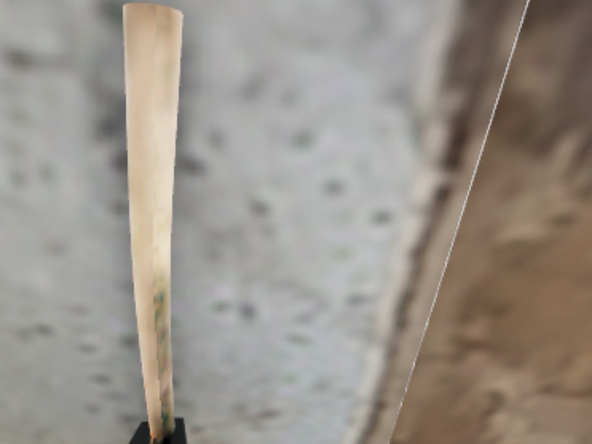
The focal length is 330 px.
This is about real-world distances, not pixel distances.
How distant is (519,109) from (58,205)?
12.3 centimetres

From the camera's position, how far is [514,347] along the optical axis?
0.139 meters

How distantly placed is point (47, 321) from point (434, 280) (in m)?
0.119

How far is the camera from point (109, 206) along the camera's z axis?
0.079 m

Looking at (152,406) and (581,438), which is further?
(581,438)

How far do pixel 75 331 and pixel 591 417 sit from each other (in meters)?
0.200

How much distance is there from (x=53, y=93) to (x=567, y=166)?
13.7 cm

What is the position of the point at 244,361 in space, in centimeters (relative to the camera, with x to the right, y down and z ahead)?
(-1.8, 4.7, 10.7)

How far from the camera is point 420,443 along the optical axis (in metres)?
0.150

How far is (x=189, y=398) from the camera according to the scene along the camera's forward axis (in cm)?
10.7

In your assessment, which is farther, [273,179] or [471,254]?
[471,254]

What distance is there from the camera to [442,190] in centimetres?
10.1

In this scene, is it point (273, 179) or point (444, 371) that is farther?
point (444, 371)

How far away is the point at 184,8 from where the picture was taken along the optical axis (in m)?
0.070

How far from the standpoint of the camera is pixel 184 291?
9.2 centimetres

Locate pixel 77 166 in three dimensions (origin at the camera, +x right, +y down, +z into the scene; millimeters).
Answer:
(-56, -14, 73)

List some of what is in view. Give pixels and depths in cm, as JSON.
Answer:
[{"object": "thin wooden stick", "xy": [163, 42], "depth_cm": 4.7}]

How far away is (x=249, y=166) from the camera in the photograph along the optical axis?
0.085 meters
